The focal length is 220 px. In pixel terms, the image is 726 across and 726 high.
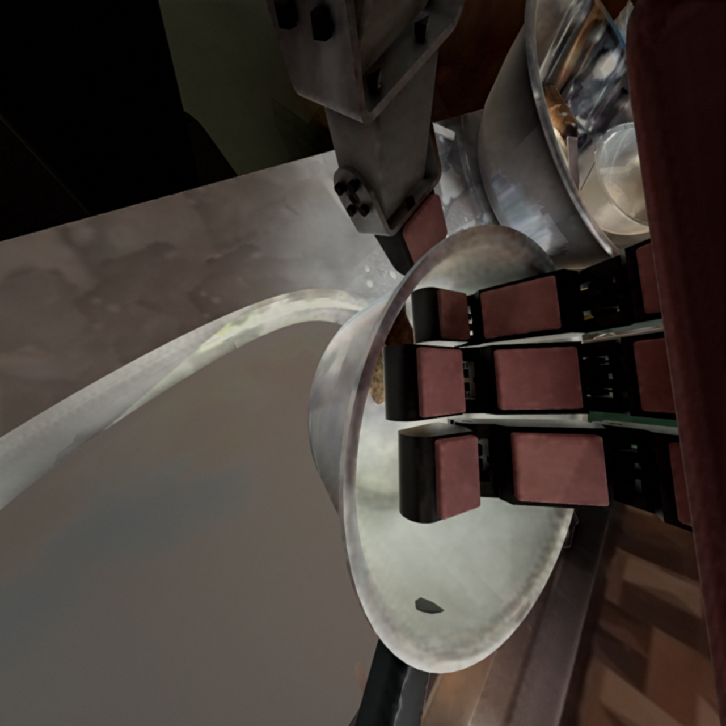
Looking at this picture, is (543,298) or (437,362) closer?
(437,362)

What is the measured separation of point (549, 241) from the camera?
277 mm

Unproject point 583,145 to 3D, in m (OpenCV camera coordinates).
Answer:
(0.383, -0.377, 0.386)

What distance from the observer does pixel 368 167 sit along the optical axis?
71mm

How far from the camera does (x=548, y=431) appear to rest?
8.2cm

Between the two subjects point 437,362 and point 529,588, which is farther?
point 529,588

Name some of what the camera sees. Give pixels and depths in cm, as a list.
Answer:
- sink basin [105, 408]: 13.3 cm

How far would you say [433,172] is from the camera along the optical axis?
0.091 meters

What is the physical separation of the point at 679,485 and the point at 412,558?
10.4 cm

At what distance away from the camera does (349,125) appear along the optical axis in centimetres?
6.4

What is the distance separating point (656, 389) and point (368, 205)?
114 millimetres

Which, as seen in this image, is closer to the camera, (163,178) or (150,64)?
(150,64)

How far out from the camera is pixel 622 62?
320 millimetres

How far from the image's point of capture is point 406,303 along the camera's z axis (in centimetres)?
15.2

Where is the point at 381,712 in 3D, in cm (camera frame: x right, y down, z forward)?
(0.6, 11.5, 7.3)

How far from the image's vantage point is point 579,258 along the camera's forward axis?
28.3 centimetres

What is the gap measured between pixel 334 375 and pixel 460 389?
47mm
